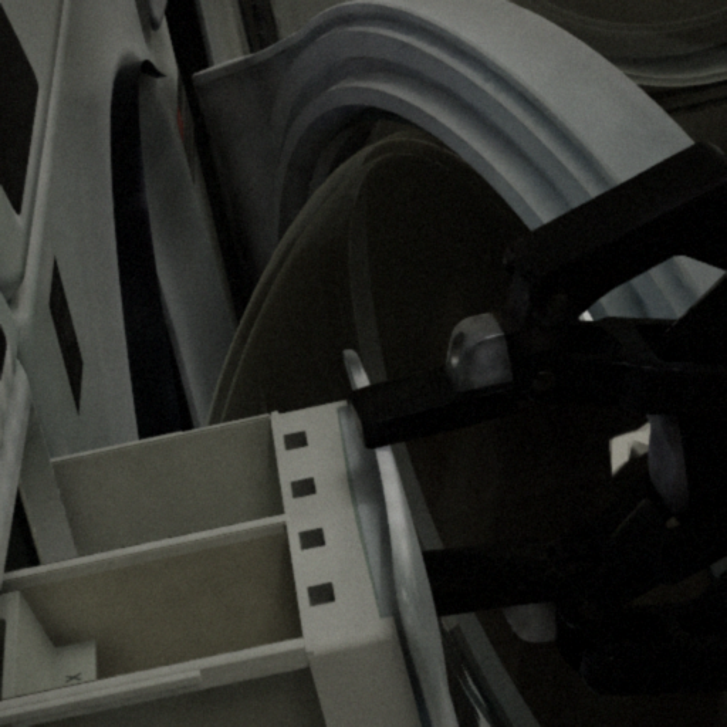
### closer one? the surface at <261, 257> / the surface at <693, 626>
surface at <693, 626>

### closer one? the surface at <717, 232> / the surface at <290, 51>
surface at <717, 232>

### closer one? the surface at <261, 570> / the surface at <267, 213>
surface at <261, 570>

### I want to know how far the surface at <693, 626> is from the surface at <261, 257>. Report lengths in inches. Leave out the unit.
28.7

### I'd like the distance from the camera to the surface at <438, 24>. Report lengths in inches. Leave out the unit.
43.0

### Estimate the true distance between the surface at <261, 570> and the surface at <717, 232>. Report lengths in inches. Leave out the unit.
5.3

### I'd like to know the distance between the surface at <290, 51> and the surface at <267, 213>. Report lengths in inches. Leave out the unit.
4.6

